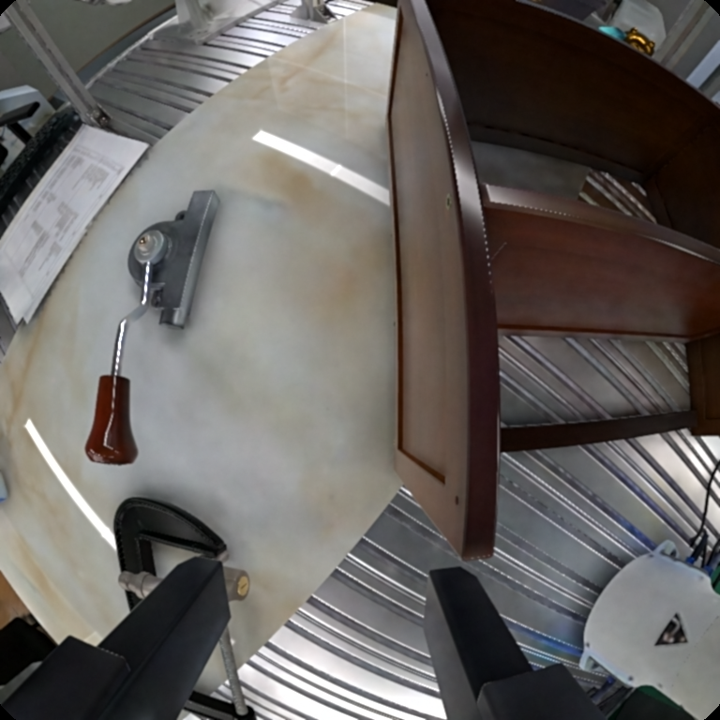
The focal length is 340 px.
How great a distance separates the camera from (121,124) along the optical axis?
362 millimetres

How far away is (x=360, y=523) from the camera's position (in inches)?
11.04

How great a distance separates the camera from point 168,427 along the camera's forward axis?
0.291 m

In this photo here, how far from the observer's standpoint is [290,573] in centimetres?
27.1

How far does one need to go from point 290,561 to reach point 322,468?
0.096 metres

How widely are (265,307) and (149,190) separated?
23.8cm

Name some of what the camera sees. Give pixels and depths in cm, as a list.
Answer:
- grey mechanism [112,441]: 20.5 cm
- printed paper sheets [26,274]: 31.2 cm

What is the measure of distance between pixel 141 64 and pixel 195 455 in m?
0.733

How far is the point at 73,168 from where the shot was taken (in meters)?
0.343

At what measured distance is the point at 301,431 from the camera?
0.962 feet

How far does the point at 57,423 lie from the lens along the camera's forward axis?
287 mm

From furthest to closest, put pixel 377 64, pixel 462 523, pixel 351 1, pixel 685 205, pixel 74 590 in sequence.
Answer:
pixel 351 1 → pixel 377 64 → pixel 685 205 → pixel 74 590 → pixel 462 523

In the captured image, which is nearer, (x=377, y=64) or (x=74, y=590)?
(x=74, y=590)

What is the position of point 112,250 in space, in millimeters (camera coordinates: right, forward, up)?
(-296, 321, 131)

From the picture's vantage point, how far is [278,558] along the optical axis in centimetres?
27.3

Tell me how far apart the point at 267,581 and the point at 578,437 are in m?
0.327

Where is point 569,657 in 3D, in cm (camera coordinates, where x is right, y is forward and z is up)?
(25.6, 24.9, -36.3)

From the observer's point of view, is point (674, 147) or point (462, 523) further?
point (674, 147)
